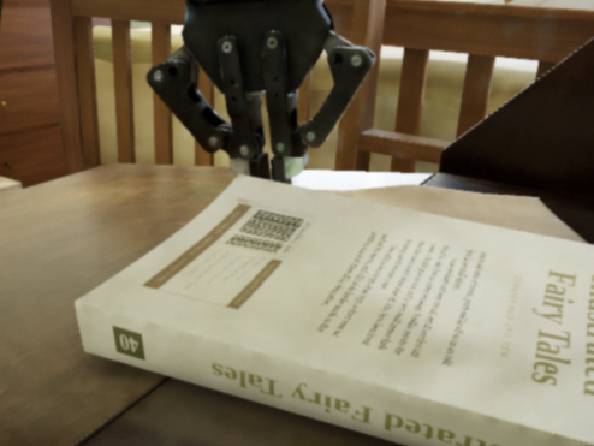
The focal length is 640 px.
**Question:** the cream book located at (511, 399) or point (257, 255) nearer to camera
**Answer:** cream book located at (511, 399)

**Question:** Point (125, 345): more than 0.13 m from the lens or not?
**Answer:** yep

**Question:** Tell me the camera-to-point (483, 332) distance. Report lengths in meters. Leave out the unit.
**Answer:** 0.217

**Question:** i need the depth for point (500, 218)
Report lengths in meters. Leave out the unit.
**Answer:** 0.388

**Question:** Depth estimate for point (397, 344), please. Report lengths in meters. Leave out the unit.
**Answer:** 0.207

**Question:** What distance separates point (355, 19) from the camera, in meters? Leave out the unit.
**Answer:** 0.933

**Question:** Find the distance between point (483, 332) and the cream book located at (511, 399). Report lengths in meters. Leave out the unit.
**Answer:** 0.037

